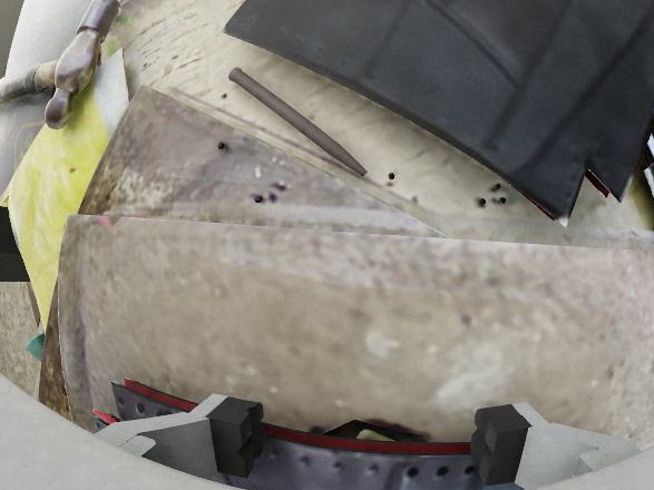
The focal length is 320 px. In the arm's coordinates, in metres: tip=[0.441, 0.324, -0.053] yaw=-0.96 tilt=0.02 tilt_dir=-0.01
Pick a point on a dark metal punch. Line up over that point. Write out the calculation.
Dark metal punch: at (266, 100)
Spot straight below the gripper: (368, 406)
Gap right in the image ~ -0.051 m
Gap up in the image ~ 0.124 m
Image right, in the arm's axes = (cos(yaw), sin(yaw)) = (cos(-0.96), sin(-0.96)) = (0.574, -0.819)
Image up, in the arm's axes = (-sin(yaw), cos(yaw)) = (0.819, 0.574)
Move = gap right * image right + gap up * image up = -0.051 * (0.574, -0.819) + 0.124 * (0.819, 0.574) = (0.072, 0.113) m
Goal = tip + move = (0.441, 0.324) + (0.072, 0.113) = (0.513, 0.437) m
Length of the move = sqrt(0.072**2 + 0.113**2) = 0.134 m
Lined up already (within 0.02 m)? 0.134 >= 0.02, so no
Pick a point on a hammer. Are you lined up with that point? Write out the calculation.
Hammer: at (99, 21)
Spot straight below the gripper: (368, 406)
Gap right in the image ~ -0.177 m
Gap up in the image ~ 0.192 m
Image right, in the arm's axes = (cos(yaw), sin(yaw)) = (cos(-0.96), sin(-0.96)) = (0.574, -0.819)
Image up, in the arm's axes = (-sin(yaw), cos(yaw)) = (0.819, 0.574)
Move = gap right * image right + gap up * image up = -0.177 * (0.574, -0.819) + 0.192 * (0.819, 0.574) = (0.056, 0.255) m
Goal = tip + move = (0.441, 0.324) + (0.056, 0.255) = (0.497, 0.579) m
Length of the move = sqrt(0.056**2 + 0.255**2) = 0.261 m
Lined up (within 0.02 m)? 0.261 >= 0.02, so no
